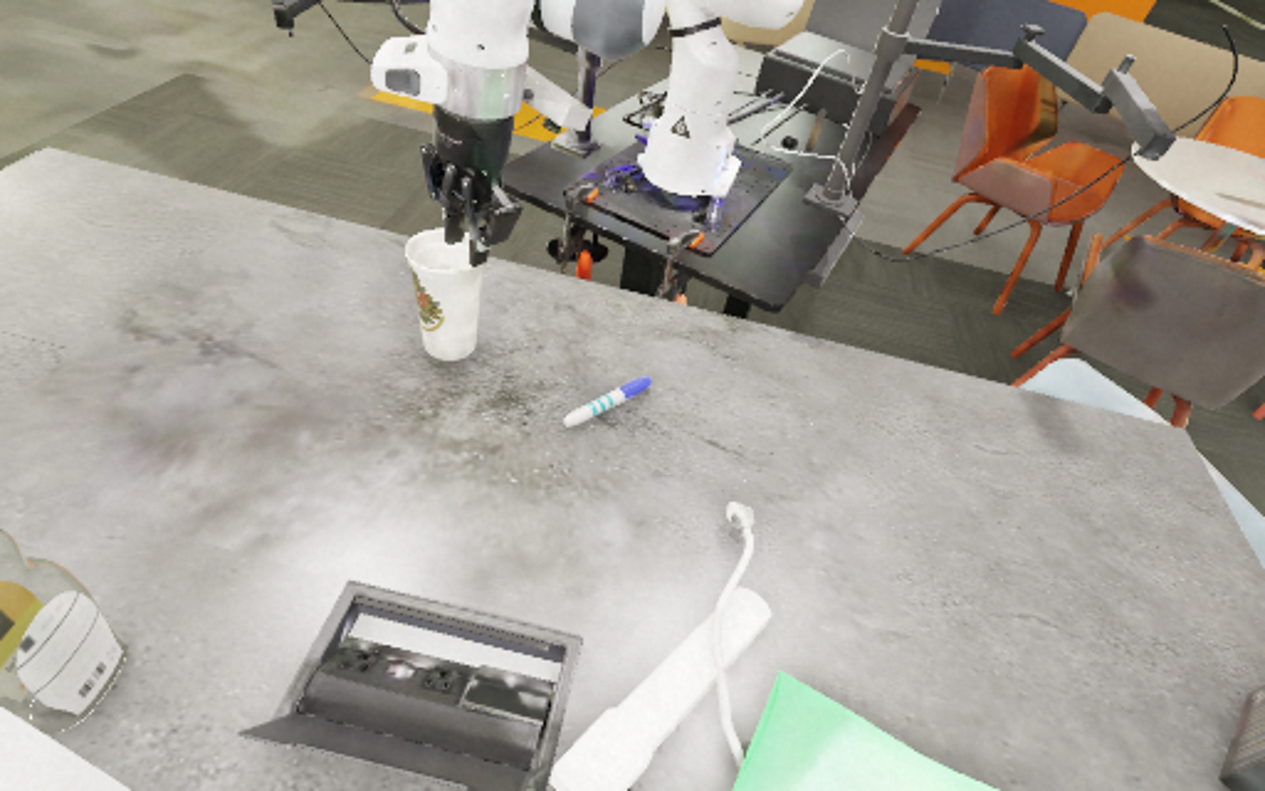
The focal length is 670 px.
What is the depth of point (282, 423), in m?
0.745
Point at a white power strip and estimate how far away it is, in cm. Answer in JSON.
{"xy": [641, 730], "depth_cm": 54.0}
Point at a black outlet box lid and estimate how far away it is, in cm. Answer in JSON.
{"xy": [310, 732], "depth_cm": 49.4}
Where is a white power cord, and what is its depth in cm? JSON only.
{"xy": [735, 510], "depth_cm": 70.7}
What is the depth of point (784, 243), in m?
1.222
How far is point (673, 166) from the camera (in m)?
1.175
